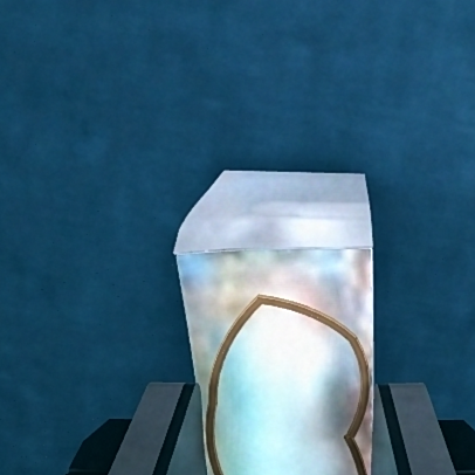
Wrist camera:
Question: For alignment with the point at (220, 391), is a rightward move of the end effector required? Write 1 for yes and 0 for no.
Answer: 0

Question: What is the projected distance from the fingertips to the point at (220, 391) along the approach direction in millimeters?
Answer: 17 mm.

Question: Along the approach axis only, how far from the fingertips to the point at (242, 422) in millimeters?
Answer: 18 mm.

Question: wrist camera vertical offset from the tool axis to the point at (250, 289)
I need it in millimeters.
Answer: Up 19 mm.

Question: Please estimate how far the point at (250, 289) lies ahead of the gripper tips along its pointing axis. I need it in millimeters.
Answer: 17 mm.

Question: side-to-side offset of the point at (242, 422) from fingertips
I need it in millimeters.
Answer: Left 8 mm.

